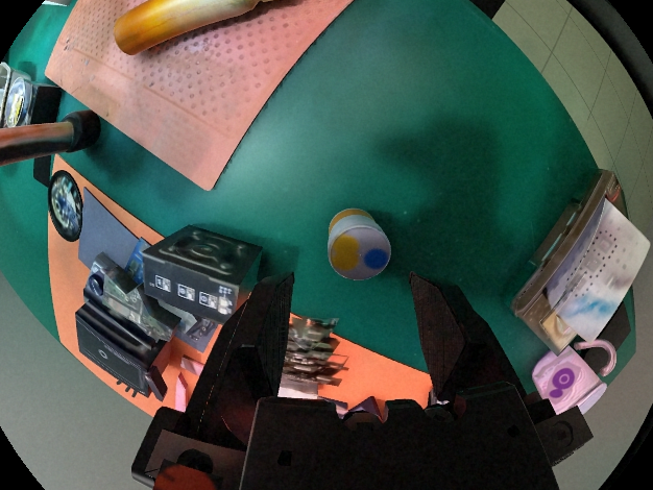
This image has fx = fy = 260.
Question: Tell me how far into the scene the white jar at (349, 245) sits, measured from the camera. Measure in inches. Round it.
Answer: 5 inches

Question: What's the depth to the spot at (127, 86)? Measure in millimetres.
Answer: 124 millimetres

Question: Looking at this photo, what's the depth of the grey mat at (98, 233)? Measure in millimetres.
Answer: 166 millimetres

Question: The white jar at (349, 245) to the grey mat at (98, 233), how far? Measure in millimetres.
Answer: 218 millimetres

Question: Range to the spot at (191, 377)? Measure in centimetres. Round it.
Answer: 23 centimetres

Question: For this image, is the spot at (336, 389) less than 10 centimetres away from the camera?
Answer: no

